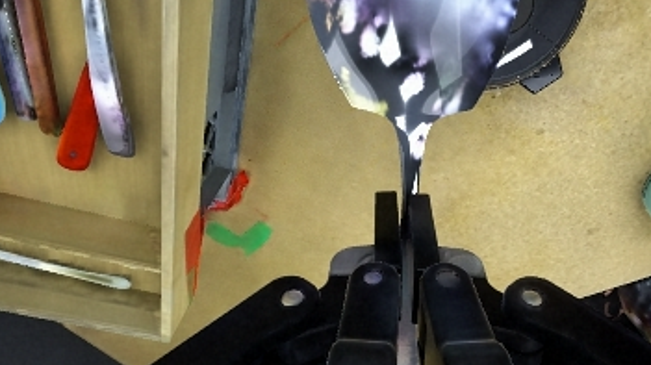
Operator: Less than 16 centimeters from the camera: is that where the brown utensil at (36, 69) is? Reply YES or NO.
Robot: NO
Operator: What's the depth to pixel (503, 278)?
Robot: Around 47.4 centimeters.
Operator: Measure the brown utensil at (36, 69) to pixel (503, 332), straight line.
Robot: I'd say 28.5 centimeters.
